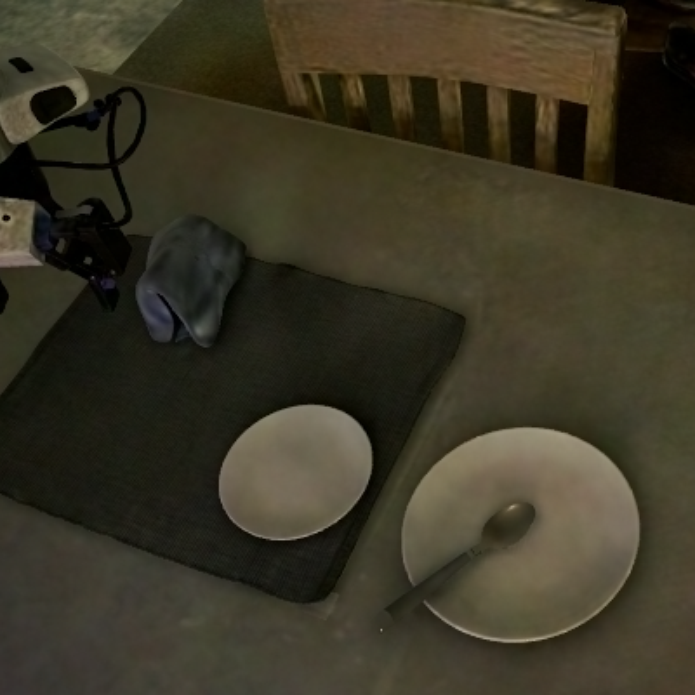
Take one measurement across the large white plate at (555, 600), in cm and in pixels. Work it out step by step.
Physical size ≈ 19.5 cm
Edges: (401, 535), (638, 535)
Size in pixels = 638 - 401 = 237 px
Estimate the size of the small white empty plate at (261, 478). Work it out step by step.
Physical size ≈ 14.1 cm
Edges: (224, 508), (368, 436)
Size in pixels = sqrt((368 - 224)^2 + (508 - 436)^2) = 161 px
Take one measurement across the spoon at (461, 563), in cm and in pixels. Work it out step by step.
Physical size ≈ 16.5 cm
Edges: (377, 631), (533, 506)
Size in pixels = sqrt((533 - 377)^2 + (631 - 506)^2) = 200 px
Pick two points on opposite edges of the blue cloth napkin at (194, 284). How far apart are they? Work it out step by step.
Physical size ≈ 8.3 cm
Edges: (146, 265), (225, 296)
Size in pixels = sqrt((225 - 146)^2 + (296 - 265)^2) = 85 px
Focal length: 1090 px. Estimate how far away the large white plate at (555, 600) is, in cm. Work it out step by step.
Distance = focal length * physical size / size in pixels = 1090 * 19.5 / 237 = 89.7 cm
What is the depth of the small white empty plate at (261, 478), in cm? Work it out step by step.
Distance = focal length * physical size / size in pixels = 1090 * 14.1 / 161 = 95.5 cm
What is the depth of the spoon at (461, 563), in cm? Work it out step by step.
Distance = focal length * physical size / size in pixels = 1090 * 16.5 / 200 = 89.9 cm
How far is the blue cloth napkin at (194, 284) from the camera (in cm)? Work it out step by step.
Distance = focal length * physical size / size in pixels = 1090 * 8.3 / 85 = 106.4 cm
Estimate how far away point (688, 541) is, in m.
0.892
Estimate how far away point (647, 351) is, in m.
1.016
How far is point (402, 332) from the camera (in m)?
1.069
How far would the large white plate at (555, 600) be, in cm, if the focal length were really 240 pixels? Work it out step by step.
Distance = focal length * physical size / size in pixels = 240 * 19.5 / 237 = 19.7 cm
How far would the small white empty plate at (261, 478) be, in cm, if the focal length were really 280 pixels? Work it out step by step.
Distance = focal length * physical size / size in pixels = 280 * 14.1 / 161 = 24.5 cm
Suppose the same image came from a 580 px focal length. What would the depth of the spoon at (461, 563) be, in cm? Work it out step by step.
Distance = focal length * physical size / size in pixels = 580 * 16.5 / 200 = 47.9 cm
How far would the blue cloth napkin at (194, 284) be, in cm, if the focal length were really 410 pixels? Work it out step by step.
Distance = focal length * physical size / size in pixels = 410 * 8.3 / 85 = 40.0 cm
